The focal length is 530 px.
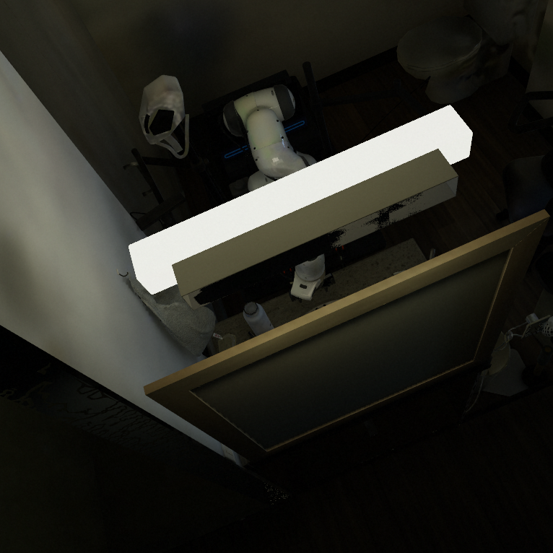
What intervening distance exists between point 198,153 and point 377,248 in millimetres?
964

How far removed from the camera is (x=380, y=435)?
2.464m

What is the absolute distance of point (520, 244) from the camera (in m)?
1.058

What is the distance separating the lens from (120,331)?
45.16 inches

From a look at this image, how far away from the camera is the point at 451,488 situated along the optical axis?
7.895ft

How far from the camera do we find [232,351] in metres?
1.011

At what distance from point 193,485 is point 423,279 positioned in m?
2.013

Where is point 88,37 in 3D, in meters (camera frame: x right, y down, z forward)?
(-0.969, -1.229, 2.740)

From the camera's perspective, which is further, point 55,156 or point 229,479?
point 229,479

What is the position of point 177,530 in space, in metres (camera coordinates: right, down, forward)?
(-0.473, 1.210, 2.537)

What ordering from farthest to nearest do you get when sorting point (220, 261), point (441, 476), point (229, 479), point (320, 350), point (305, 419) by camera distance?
point (441, 476)
point (229, 479)
point (305, 419)
point (320, 350)
point (220, 261)

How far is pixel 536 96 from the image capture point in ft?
8.574

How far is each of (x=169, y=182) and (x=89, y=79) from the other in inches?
45.00

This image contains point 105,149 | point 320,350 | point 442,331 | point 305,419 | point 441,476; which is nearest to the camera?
point 320,350

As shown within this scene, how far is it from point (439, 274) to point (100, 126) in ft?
5.272

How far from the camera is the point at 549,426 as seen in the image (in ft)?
8.000

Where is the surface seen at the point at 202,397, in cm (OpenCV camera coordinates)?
(-15.7, 25.7, 113.0)

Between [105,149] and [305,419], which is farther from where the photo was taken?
[105,149]

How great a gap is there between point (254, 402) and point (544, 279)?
150.3 cm

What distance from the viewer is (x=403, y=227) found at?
121.52 inches

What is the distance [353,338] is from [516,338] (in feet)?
5.987

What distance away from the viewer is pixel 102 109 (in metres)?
2.302

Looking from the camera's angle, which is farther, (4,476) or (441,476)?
(441,476)
